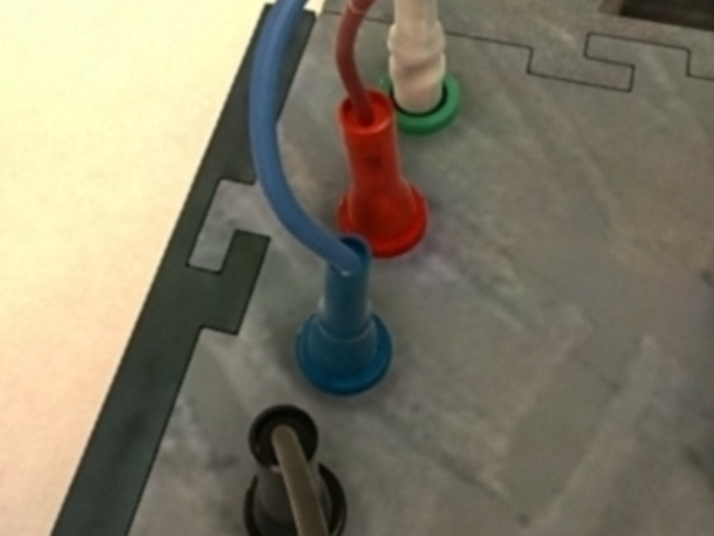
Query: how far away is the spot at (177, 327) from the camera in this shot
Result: 144 millimeters.
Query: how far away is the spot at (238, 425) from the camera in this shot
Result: 137 millimeters.
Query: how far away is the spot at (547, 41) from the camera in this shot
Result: 168 millimeters.
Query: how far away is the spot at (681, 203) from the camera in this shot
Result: 152 millimeters.
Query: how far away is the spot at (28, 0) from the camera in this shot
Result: 282 millimeters.
